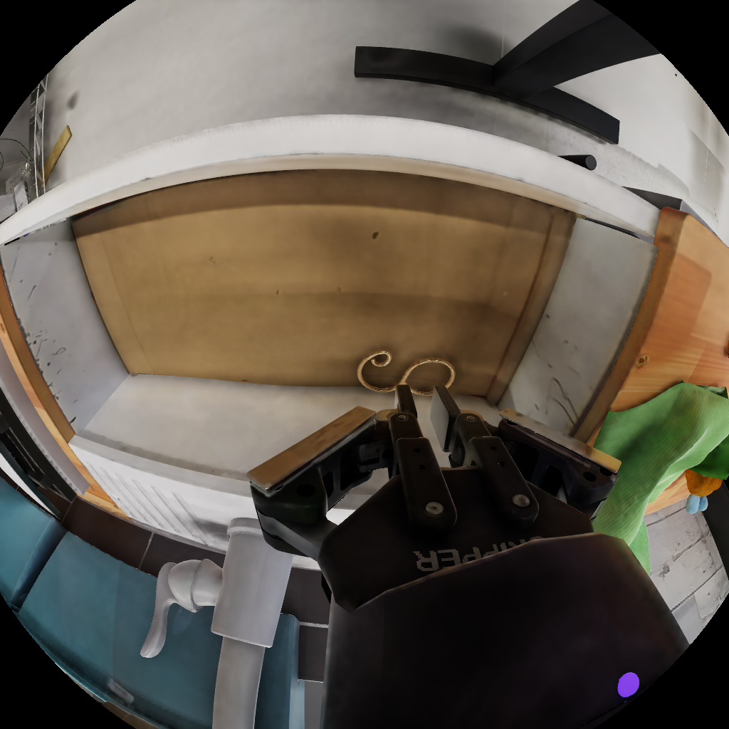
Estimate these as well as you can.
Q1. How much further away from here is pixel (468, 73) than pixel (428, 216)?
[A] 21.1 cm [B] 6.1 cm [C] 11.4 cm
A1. A

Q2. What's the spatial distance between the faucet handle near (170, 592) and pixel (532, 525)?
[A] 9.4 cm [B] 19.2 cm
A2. B

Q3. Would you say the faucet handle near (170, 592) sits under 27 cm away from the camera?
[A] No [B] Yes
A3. B

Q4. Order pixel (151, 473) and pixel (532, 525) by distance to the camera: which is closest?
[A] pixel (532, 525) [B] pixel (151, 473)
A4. A

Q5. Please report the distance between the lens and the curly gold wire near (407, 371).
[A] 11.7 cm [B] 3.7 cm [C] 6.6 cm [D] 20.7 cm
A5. D

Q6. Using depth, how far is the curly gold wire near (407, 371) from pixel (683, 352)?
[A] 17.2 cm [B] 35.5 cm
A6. A

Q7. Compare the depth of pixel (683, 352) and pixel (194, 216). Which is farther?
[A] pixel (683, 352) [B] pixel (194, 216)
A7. B

